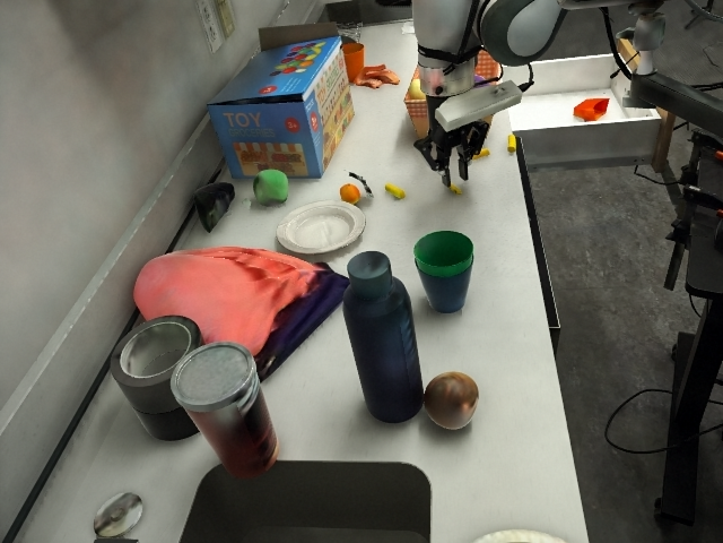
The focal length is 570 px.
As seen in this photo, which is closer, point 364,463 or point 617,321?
point 364,463

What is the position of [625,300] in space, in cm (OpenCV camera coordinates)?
(89.9, 9.8, 195.4)

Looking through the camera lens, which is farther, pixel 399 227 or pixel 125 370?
pixel 399 227

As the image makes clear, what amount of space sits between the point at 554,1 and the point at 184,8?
73.8cm

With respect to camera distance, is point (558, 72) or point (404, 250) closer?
point (404, 250)

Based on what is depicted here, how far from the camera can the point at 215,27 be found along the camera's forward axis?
1273 mm

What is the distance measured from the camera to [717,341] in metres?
1.279

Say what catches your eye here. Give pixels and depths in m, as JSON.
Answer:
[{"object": "dark blue bottle", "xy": [372, 334], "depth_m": 0.581}, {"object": "blue cup", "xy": [440, 290], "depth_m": 0.768}, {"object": "blue toy box", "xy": [287, 105], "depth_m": 1.057}, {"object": "green cup", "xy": [453, 256], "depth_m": 0.810}, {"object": "white plate", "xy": [314, 238], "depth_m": 0.989}]

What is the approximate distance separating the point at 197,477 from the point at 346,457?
0.576 feet

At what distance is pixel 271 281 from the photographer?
86.2cm

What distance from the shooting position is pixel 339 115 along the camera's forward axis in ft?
4.076

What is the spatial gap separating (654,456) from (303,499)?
3.875 ft

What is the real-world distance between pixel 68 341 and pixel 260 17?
1165 millimetres

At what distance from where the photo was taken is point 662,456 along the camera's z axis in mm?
1514

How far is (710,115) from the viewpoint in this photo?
546 millimetres

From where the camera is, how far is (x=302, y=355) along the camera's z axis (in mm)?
788

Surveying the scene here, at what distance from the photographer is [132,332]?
2.375ft

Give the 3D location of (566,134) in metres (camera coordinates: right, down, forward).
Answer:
(0.468, -0.313, 1.308)
